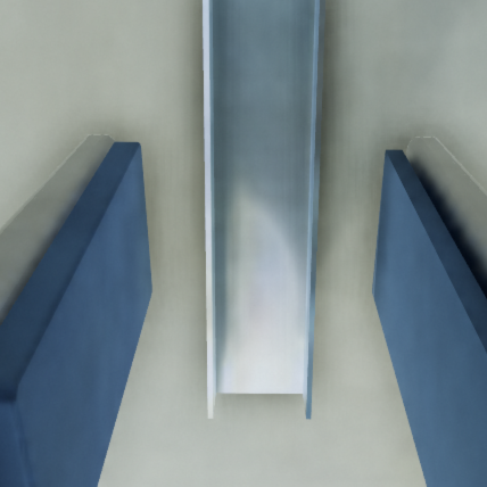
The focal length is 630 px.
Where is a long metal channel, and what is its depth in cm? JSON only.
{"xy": [255, 43], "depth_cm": 7.1}
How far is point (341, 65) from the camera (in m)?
0.085
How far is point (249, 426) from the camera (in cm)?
10.0
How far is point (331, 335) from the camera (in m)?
0.095
